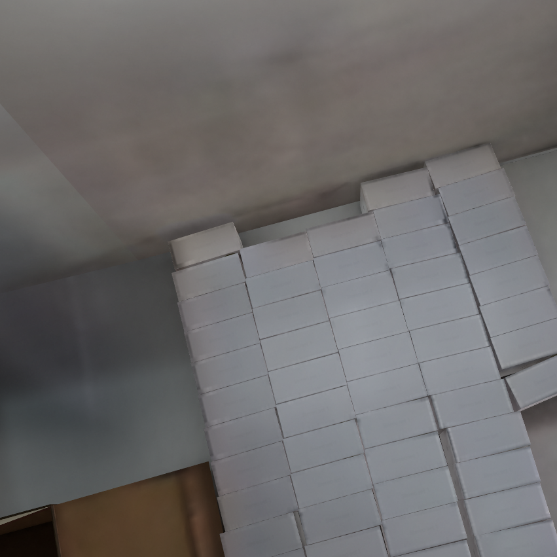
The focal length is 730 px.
What's the depth to the spot at (344, 393)? About 100.8 centimeters.
What's the depth to the box located at (429, 207)? About 107.6 centimeters.
What's the depth to the spot at (273, 402)? About 101.4 centimeters.
What's the depth to the spot at (192, 229)? About 113.1 centimeters.
What's the depth to the spot at (59, 429)? About 112.3 centimeters.
What's the depth to the spot at (143, 339)? About 115.2 centimeters.
Range to the spot at (215, 211)? About 109.1 centimeters.
